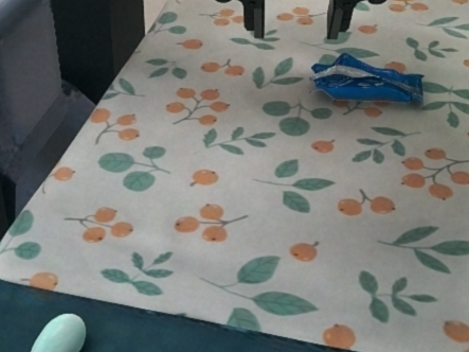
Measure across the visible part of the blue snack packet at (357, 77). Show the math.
Real size ~ 11.7 cm
Opposite edges: (313, 75), (421, 80)
Apparent size = sqrt((421 - 313)**2 + (80 - 75)**2) = 108 px
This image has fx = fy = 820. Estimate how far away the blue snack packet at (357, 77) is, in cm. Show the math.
Depth = focal length * real size / apparent size = 820 * 11.7 / 108 = 88.8 cm
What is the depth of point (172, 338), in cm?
60.1
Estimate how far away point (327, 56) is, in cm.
94.3
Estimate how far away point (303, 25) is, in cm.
100.6
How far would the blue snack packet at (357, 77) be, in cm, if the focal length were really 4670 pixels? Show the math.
Depth = focal length * real size / apparent size = 4670 * 11.7 / 108 = 505.9 cm
